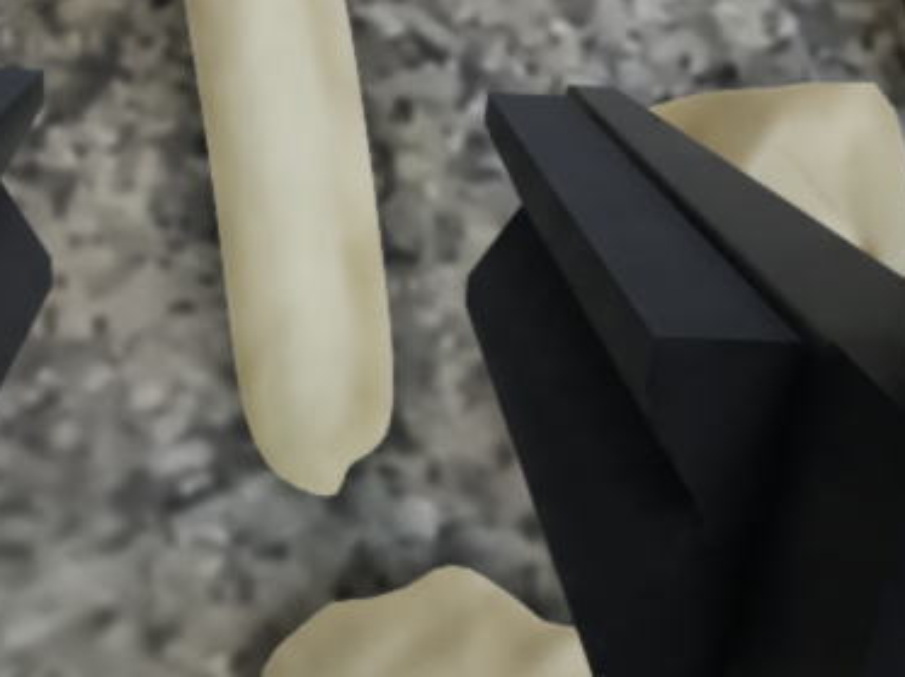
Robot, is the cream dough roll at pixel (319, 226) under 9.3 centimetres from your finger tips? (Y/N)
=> Y
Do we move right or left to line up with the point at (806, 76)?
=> From what I can see, right.
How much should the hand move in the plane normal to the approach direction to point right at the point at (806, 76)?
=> Move 9.6 centimetres right and 1.1 centimetres down.
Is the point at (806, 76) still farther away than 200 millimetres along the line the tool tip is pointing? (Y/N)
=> N
